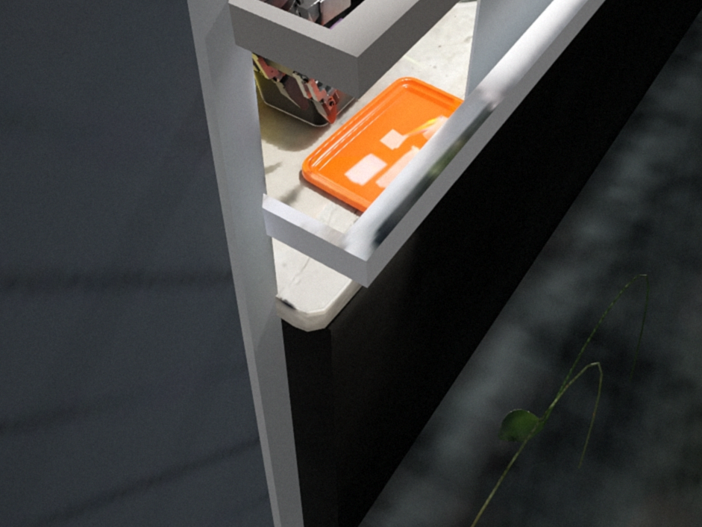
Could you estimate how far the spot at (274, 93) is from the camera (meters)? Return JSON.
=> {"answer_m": 0.949}
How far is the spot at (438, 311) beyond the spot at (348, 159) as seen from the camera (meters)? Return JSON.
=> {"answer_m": 0.210}
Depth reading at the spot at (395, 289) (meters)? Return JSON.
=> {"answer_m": 0.935}
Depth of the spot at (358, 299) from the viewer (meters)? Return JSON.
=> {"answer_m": 0.847}
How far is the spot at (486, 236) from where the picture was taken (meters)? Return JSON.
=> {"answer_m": 1.178}
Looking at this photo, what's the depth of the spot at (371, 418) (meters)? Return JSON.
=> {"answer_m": 1.073}
